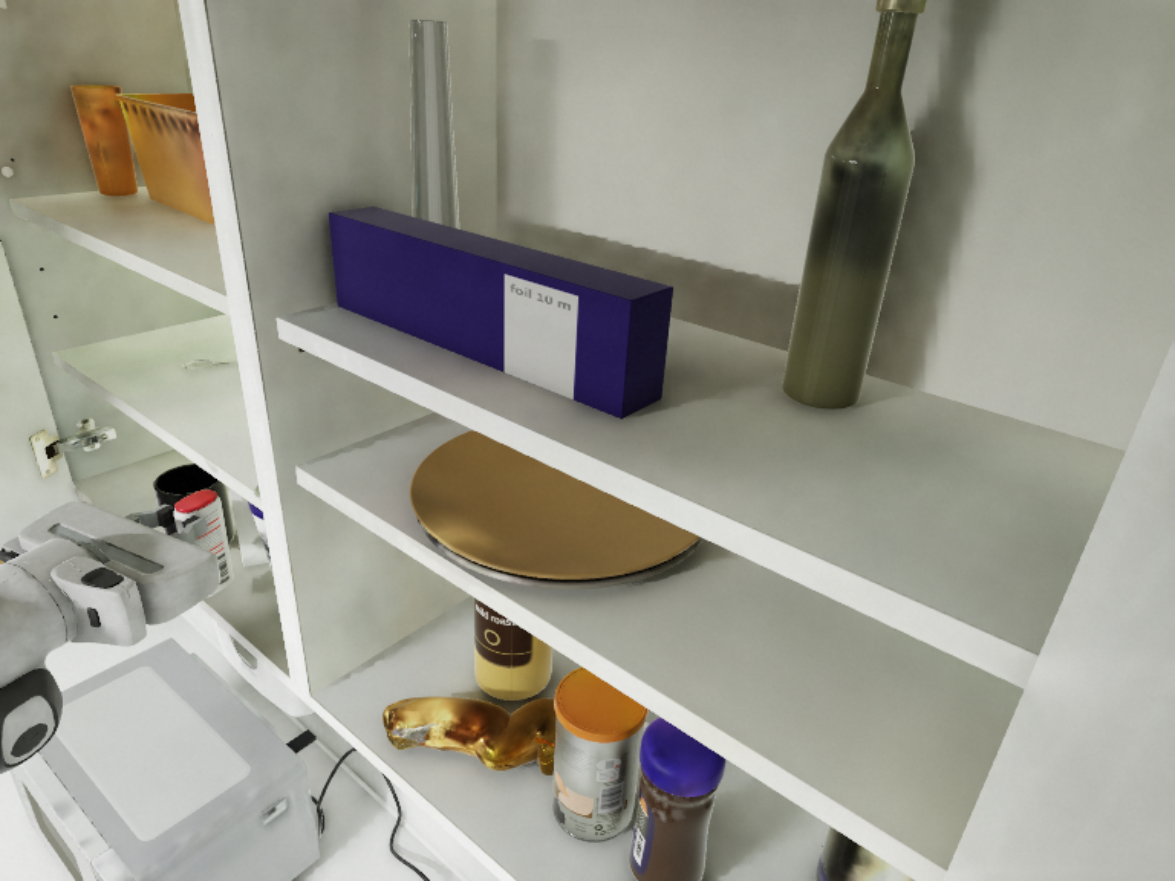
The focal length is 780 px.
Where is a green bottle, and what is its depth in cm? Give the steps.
Location: (878, 155)
Edges: (817, 193), (903, 210)
Size in pixels = sqrt((903 - 817)^2 + (210 - 193)^2) = 88 px
True size ≈ 5.1 cm
Distance from the camera = focal length * true size / size in pixels = 780 * 5.1 / 88 = 45.2 cm
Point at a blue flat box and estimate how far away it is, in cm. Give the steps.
Location: (409, 262)
Edges: (480, 362), (512, 243)
Size in pixels = sqrt((512 - 480)^2 + (362 - 243)^2) = 123 px
True size ≈ 8.6 cm
Distance from the camera = focal length * true size / size in pixels = 780 * 8.6 / 123 = 54.5 cm
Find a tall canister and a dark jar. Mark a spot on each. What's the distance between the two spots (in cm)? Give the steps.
Tall canister: pixel (611, 779), depth ≈ 62.2 cm
Dark jar: pixel (670, 846), depth ≈ 59.0 cm
Gap in the image plane ≈ 5.8 cm
Depth gap = 62.2 - 59.0 = 3.2 cm
Distance = sqrt(gap in the image plane^2 + depth gap^2) = sqrt(5.8^2 + 3.2^2) = 6.6 cm
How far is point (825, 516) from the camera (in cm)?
39.4
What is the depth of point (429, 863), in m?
1.345
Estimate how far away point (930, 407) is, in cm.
52.3
